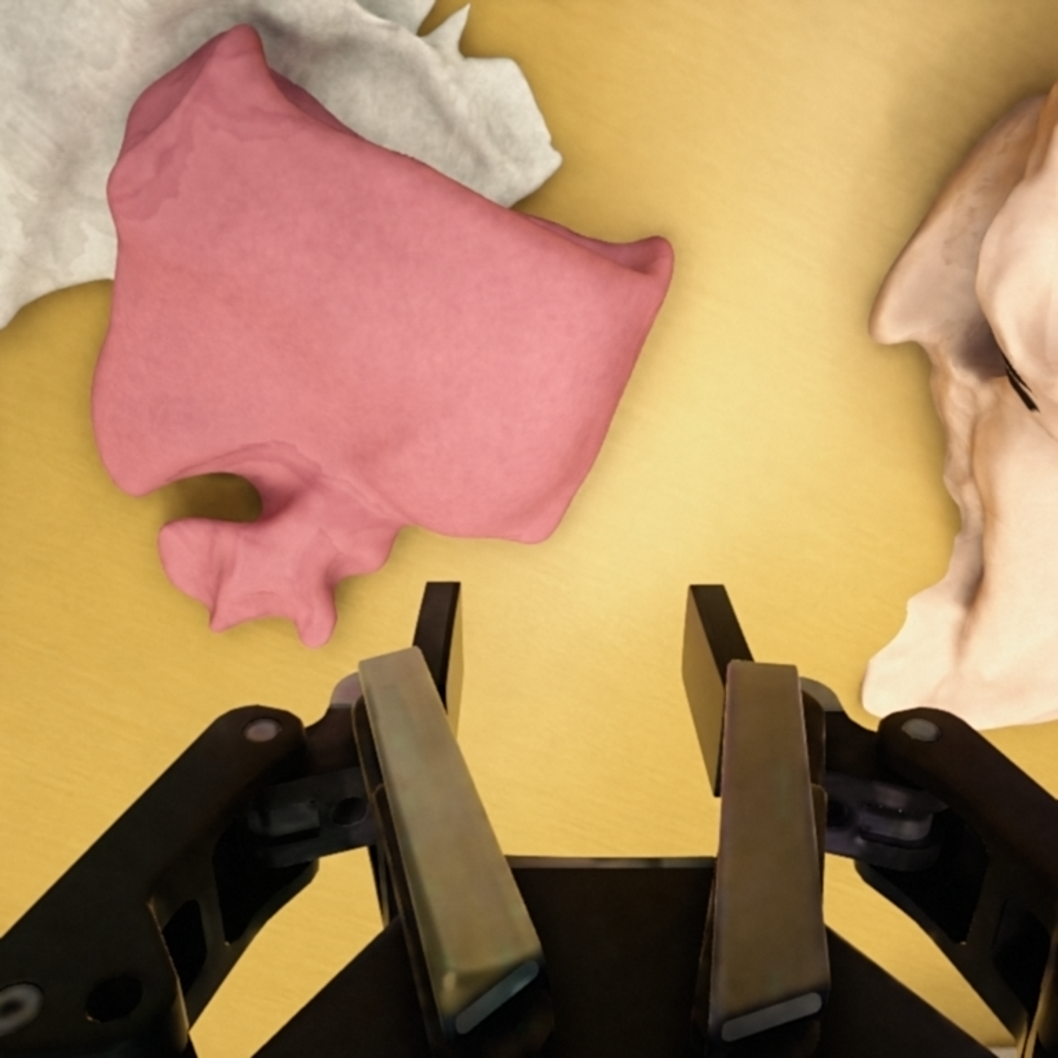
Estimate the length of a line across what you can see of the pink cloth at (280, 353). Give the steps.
Physical span ≈ 17.0 cm
Endpoints: (115, 269), (571, 502)
Span in pixels = √((571 - 115)² + (502 - 269)²) = 512 px
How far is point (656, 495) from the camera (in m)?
0.376
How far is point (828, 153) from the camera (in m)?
0.323
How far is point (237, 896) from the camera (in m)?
0.139
